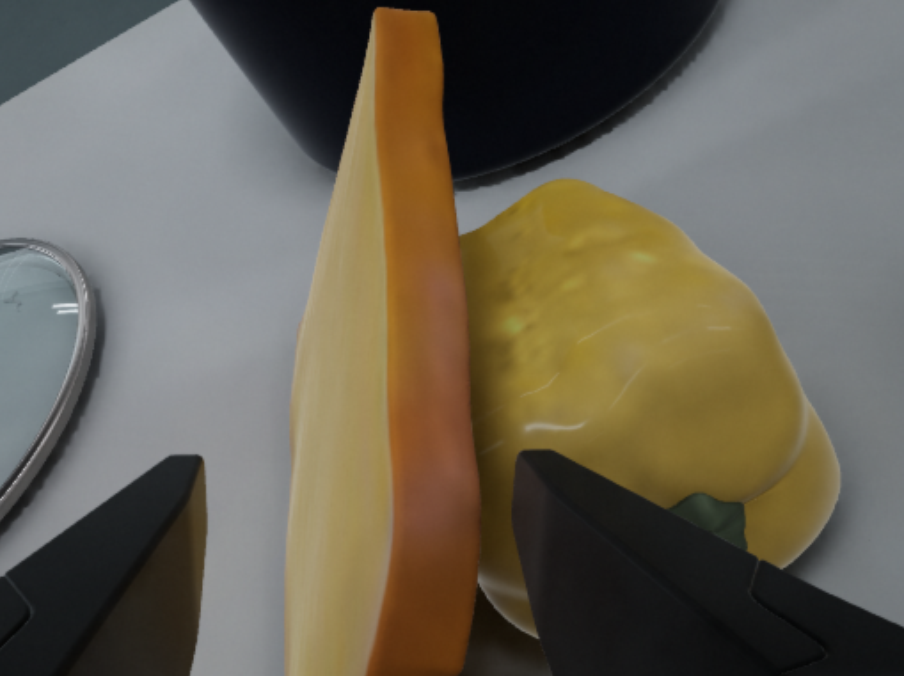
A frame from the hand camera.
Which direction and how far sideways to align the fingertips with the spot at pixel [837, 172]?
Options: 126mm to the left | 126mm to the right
126mm to the right
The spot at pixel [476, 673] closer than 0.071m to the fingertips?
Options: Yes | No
No
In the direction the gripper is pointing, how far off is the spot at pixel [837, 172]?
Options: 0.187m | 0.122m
0.122m
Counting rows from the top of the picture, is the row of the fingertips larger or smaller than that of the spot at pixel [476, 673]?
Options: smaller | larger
smaller
